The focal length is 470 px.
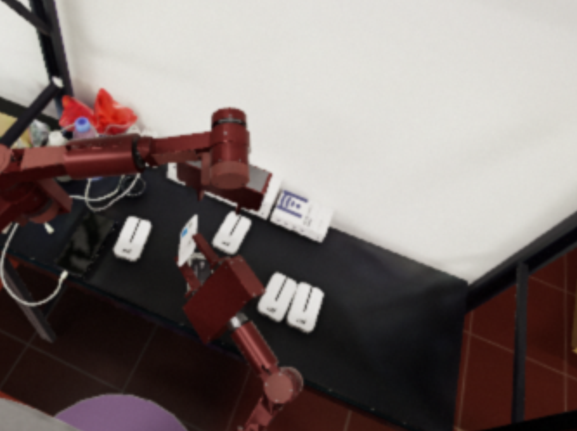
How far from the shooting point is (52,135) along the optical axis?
1.01 metres

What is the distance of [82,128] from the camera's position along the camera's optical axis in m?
1.00

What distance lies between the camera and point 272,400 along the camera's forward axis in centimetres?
82.0

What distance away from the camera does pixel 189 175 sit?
2.666 feet

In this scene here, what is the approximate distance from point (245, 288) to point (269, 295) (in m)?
0.29

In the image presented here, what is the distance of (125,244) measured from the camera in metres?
1.07

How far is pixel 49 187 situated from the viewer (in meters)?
0.71

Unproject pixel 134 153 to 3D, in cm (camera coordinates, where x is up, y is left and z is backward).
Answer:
(8.8, 22.0, -63.0)

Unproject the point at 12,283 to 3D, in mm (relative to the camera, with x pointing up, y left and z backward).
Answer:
(-186, 764, -1205)

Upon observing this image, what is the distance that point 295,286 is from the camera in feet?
3.69

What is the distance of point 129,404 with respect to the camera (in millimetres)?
1396

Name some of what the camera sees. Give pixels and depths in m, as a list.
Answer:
- white pocket router [231, 231]: 1.157 m
- black rectangular slab [73, 260]: 1.024 m
